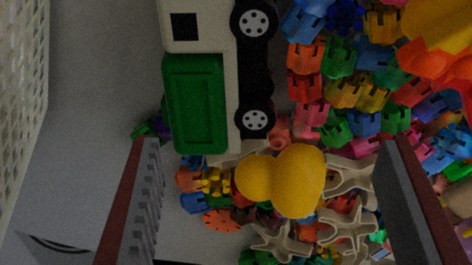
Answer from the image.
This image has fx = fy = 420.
**What's the approach-axis offset to the spot at column 200, row 169 from the fingertips? Use m. A rough figure will do. Tell me briefly.**
0.09 m in the pointing direction.

**Check the distance from my fingertips to the spot at column 462, row 55. Use m. A rough figure will do. Tell me briefly.**
0.10 m.

**Relative to my gripper, is the spot at column 200, row 169 on the left or the right? Answer in a sentence.**
Pretty sure it's left.

**After a 0.055 m push forward along its pointing axis, is the end effector still shy of the spot at column 230, row 64?**
yes

**Should the end effector go left or right so it's aligned with the spot at column 230, row 64? Tell me briefly.**
left

